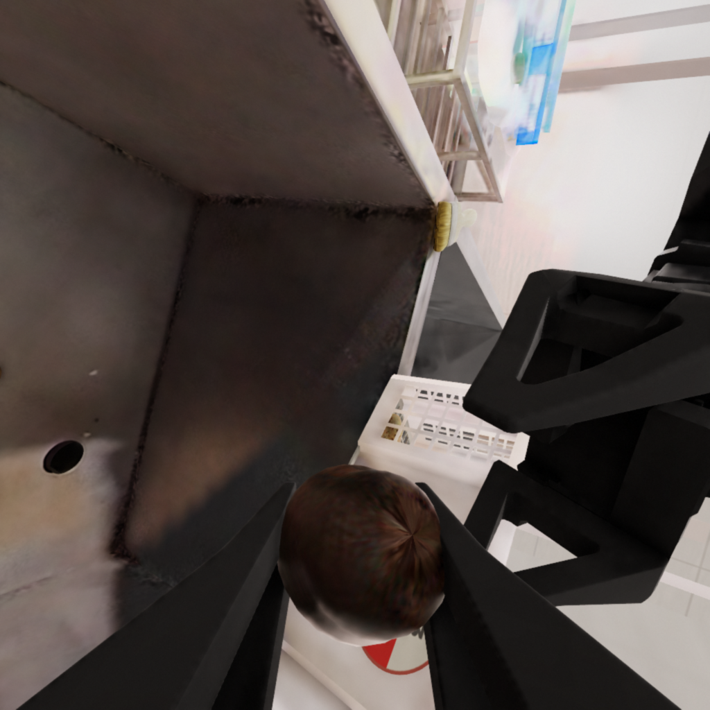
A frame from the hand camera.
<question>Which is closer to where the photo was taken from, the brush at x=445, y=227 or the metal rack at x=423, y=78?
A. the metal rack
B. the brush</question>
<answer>B.</answer>
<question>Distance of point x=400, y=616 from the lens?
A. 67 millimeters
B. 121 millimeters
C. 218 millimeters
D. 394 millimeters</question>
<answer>A.</answer>
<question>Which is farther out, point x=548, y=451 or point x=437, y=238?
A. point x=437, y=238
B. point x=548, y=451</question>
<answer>A.</answer>
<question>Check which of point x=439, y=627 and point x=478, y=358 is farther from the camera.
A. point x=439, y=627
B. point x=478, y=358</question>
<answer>B.</answer>
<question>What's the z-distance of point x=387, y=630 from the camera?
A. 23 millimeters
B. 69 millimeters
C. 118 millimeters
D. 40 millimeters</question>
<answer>B.</answer>
